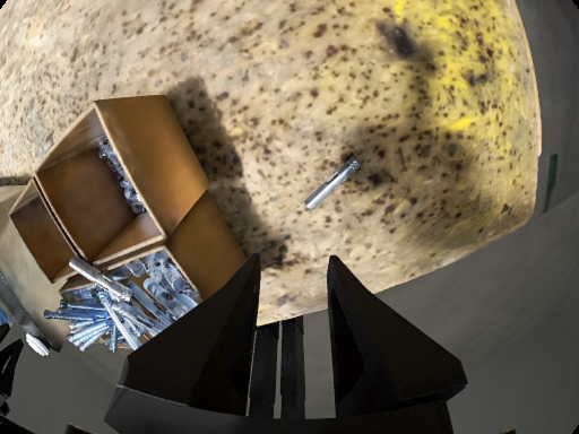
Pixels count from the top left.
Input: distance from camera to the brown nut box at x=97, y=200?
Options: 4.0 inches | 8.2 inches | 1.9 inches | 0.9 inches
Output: 8.2 inches
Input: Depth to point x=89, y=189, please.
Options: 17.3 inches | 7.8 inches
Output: 7.8 inches
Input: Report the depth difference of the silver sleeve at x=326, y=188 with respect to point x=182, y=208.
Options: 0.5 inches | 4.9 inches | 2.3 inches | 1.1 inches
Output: 2.3 inches
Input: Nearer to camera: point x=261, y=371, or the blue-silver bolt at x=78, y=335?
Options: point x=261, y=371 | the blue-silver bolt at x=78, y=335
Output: the blue-silver bolt at x=78, y=335
